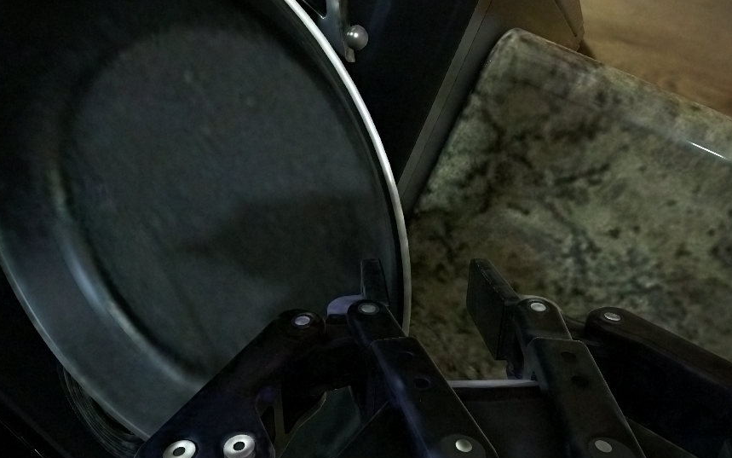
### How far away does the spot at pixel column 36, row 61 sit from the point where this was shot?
23.8 cm

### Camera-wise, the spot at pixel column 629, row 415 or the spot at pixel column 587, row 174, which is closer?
the spot at pixel column 629, row 415

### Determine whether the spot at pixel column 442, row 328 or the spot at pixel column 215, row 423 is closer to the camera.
the spot at pixel column 215, row 423

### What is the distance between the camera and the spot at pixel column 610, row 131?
20.7 cm

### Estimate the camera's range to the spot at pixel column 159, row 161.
24.5 cm

